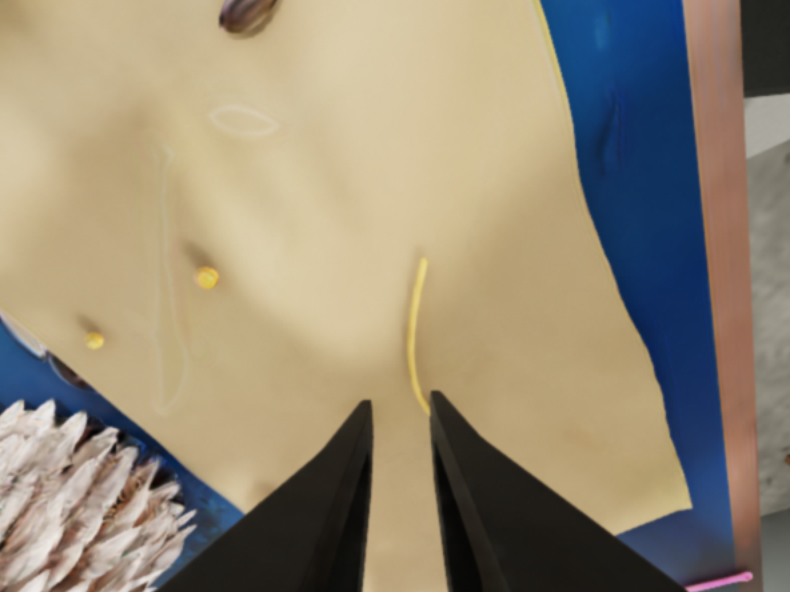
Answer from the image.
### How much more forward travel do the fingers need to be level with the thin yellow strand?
2.8 centimetres.

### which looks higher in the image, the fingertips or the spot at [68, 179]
The spot at [68, 179] is higher in the image.

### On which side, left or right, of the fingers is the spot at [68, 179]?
Left, as far as I can tell.

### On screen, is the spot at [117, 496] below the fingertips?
Yes.

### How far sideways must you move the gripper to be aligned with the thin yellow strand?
That's 0.8 centimetres right.

